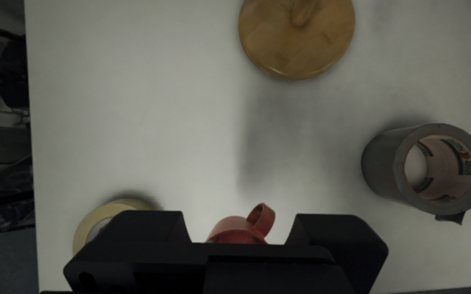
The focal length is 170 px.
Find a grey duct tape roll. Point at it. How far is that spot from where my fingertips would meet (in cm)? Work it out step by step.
Where the fingertips would meet: pixel (237, 239), depth ≈ 14.8 cm
Grey duct tape roll: pixel (455, 149), depth ≈ 19.6 cm
Ahead = object depth - fingertip depth = 19.6 - 14.8 = 4.8 cm
Right of the fingertips ≈ 25.6 cm
Down from the fingertips ≈ -7.9 cm
Straight-line distance = √(ahead² + right² + down²) = √(4.8² + 25.6² + (-7.9)²) = 27.2 cm
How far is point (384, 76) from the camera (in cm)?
24.1
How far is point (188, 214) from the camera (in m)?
0.242
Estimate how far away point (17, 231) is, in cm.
100.4
